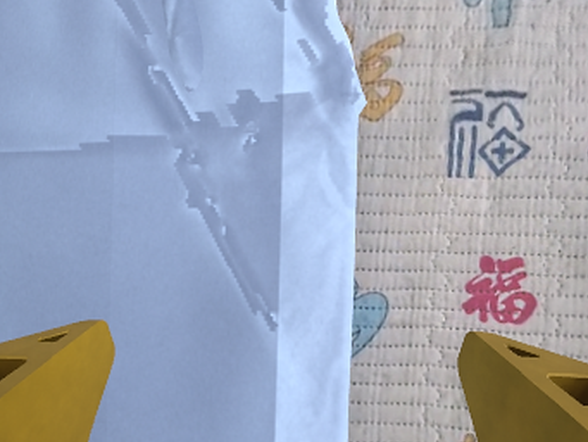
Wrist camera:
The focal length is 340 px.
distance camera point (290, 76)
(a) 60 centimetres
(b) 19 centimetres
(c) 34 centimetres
b
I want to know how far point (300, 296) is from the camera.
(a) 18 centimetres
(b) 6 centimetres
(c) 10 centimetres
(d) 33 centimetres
a
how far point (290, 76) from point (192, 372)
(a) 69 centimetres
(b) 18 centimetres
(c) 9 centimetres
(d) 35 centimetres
b
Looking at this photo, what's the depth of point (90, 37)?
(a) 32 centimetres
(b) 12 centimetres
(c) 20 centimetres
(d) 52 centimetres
c
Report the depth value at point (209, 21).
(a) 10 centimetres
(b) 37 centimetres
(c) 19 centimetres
c
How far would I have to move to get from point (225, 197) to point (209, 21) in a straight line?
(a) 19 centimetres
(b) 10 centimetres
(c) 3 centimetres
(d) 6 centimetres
b
